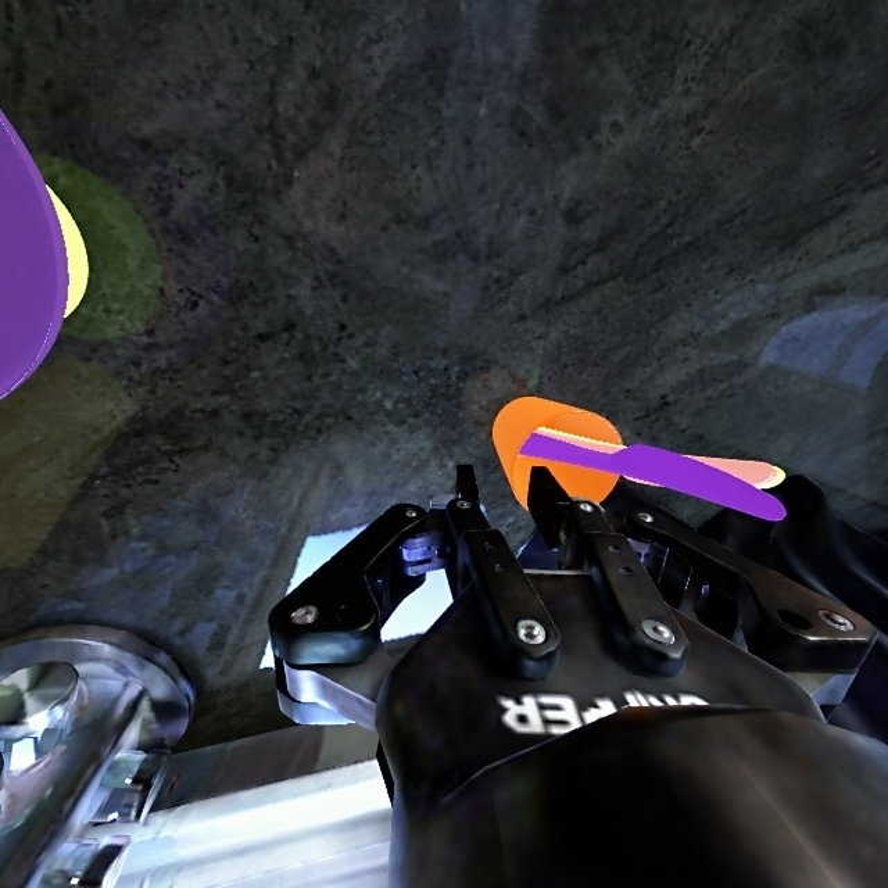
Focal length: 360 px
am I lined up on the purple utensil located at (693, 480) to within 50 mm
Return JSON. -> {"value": false}
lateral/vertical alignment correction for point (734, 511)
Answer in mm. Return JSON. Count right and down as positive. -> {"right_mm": 279, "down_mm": 115}
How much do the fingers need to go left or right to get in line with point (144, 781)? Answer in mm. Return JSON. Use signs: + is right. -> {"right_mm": -268}
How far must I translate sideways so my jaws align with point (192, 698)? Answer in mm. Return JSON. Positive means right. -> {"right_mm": -270}
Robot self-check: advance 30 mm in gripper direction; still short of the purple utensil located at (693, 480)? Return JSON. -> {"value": false}
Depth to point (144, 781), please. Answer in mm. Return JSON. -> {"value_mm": 290}
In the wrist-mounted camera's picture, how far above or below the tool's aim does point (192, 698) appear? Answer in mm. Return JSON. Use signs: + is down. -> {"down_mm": 277}
